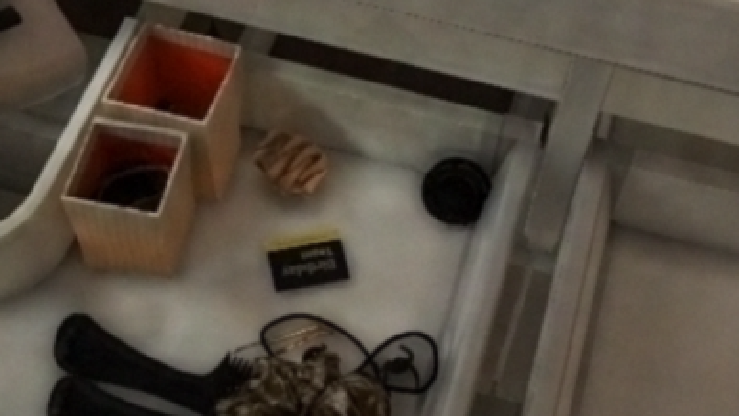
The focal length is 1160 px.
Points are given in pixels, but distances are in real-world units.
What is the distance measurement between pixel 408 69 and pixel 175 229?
488 millimetres

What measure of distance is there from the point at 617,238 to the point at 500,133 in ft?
0.386

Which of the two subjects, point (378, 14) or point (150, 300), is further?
point (150, 300)

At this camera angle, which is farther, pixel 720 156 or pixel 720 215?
pixel 720 156

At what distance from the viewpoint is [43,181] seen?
2.430ft

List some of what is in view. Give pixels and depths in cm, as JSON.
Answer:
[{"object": "black comb", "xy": [113, 367], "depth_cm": 74.2}, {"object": "small dark rectangular packet", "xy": [295, 259], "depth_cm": 79.2}]

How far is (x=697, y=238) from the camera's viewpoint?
2.650ft

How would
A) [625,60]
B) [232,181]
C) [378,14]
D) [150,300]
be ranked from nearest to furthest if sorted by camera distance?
[625,60]
[378,14]
[150,300]
[232,181]

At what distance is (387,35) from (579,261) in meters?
0.186

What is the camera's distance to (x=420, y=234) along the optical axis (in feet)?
2.664

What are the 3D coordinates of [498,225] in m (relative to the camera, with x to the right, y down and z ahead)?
(0.082, 0.011, 0.737)

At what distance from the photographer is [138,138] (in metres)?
0.761

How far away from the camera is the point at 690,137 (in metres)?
1.165

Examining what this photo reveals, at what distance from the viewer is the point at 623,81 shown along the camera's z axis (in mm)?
709

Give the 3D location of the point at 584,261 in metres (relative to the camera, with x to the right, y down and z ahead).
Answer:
(0.133, 0.033, 0.723)

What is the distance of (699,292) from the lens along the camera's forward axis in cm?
79.3

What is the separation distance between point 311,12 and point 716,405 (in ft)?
1.184

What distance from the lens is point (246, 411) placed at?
687 mm
